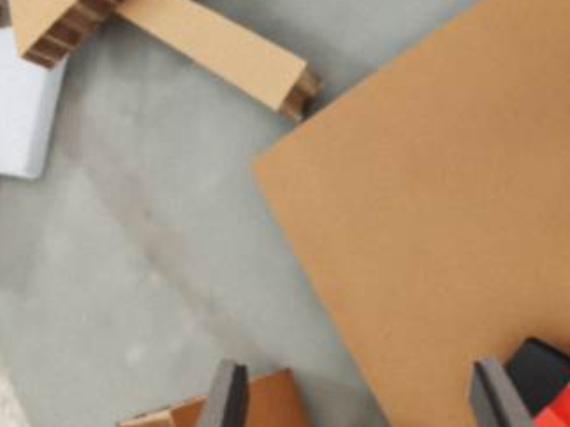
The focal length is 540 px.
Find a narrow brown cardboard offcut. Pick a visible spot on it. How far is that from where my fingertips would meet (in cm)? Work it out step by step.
Where the fingertips would meet: at (360, 382), depth ≈ 13.9 cm
Narrow brown cardboard offcut: at (187, 21), depth ≈ 26.1 cm
Ahead = object depth - fingertip depth = 26.1 - 13.9 = 12.2 cm
Right of the fingertips ≈ -8.0 cm
Down from the fingertips ≈ -14.1 cm
Straight-line distance = √(ahead² + right² + down²) = √(12.2² + (-8.0)² + (-14.1)²) = 20.3 cm
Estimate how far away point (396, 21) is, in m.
0.247
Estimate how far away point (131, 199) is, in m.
0.291
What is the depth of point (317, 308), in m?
0.244
